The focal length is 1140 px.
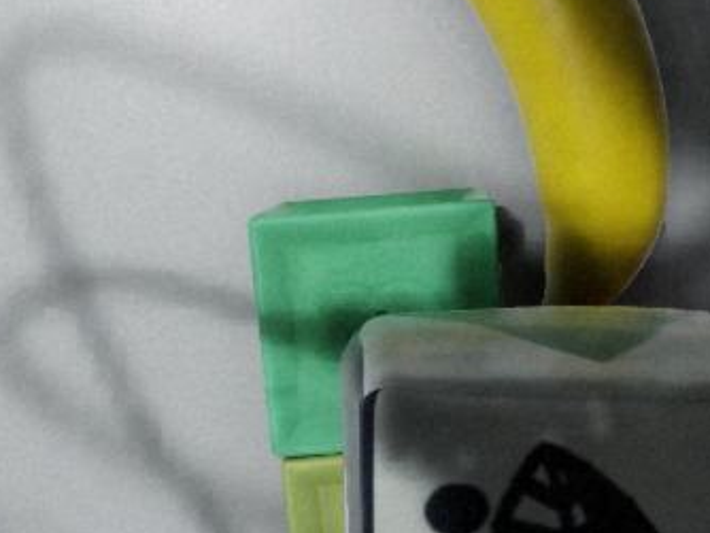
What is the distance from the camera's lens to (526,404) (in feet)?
0.564

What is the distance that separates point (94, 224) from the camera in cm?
30.6

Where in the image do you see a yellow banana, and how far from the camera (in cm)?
(558,43), 26.0 cm

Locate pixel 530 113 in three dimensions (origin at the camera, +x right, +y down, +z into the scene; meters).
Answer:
(0.042, -0.037, 0.272)

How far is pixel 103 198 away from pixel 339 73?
0.070 meters

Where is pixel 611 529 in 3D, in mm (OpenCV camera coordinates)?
(39, 40, 172)

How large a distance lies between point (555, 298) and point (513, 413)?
118mm

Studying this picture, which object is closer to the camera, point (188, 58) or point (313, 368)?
point (313, 368)

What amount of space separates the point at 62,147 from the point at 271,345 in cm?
9.2

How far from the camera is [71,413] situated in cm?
31.3

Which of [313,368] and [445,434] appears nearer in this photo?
[445,434]

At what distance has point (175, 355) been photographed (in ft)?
1.016

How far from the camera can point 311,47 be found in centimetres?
29.8

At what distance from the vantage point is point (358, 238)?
0.824 feet

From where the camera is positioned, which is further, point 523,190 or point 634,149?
point 523,190

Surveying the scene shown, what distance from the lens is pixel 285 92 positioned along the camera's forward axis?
0.299 m

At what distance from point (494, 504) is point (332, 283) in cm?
9.0

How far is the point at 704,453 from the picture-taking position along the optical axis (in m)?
0.170
